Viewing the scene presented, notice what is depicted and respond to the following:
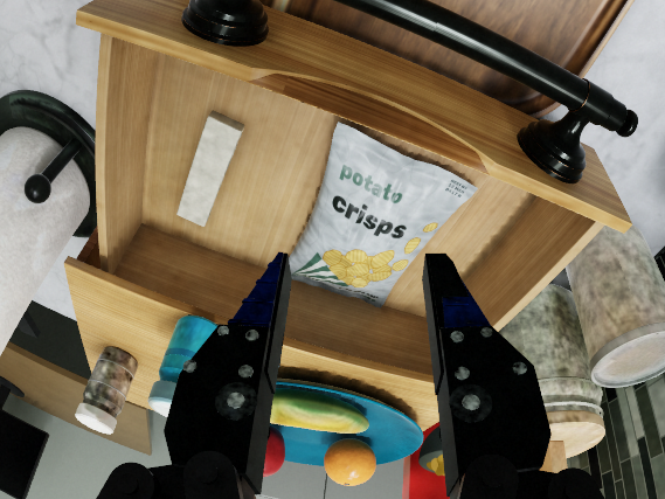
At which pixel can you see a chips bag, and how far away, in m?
[372, 226], 0.369 m

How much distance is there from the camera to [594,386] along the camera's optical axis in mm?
415

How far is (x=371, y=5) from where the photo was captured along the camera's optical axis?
0.704 feet

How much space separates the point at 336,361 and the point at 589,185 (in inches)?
9.85

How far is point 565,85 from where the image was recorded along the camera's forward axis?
0.230m

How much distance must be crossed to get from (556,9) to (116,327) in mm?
478

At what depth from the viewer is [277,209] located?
0.412 metres

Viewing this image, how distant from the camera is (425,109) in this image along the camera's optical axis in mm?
256

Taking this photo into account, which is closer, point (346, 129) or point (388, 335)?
point (346, 129)

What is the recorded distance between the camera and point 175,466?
0.318 ft

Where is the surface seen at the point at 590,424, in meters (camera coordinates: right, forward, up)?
(0.252, 0.384, -0.185)

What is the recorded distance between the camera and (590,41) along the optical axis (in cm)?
28.3

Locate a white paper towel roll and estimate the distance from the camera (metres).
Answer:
(2, 245), 0.348 metres

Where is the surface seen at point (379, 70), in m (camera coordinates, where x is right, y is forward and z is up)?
(0.029, 0.269, 0.112)

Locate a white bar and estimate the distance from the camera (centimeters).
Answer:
(196, 192), 39.4 centimeters

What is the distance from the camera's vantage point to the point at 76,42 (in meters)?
0.350

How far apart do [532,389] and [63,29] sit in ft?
1.484

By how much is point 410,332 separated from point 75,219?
392mm

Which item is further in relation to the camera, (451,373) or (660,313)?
(660,313)

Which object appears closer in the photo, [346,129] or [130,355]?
[346,129]
